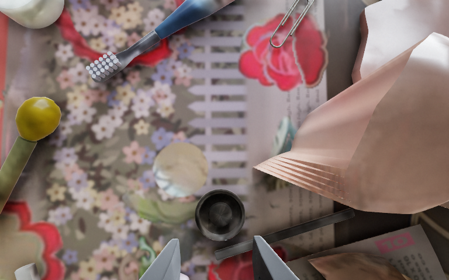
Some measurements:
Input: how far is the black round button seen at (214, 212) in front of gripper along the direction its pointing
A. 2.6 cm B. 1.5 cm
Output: A.
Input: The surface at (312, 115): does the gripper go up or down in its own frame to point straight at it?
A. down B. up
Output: B.
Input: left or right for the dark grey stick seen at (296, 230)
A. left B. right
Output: B.
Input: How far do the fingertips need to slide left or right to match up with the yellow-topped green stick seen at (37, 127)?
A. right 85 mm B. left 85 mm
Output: B.
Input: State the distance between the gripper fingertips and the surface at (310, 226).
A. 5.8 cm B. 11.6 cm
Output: A.
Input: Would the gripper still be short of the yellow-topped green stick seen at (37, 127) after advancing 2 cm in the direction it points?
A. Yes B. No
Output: A.
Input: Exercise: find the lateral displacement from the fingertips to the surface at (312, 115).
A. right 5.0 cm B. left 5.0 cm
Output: A.
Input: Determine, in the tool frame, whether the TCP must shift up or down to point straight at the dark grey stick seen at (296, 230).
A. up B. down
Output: B.
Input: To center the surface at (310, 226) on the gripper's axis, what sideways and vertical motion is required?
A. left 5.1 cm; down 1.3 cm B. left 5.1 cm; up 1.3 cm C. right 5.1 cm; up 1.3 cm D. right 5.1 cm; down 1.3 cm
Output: D.
